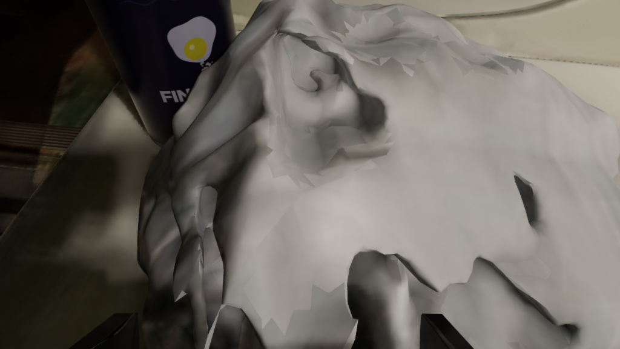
The camera depth at the spot at (402,79) is 156 mm.
The camera depth at the spot at (258,248) is 98 mm.
The camera depth at the spot at (163,333) is 170 mm.
The camera depth at the spot at (195,93) is 223 mm.
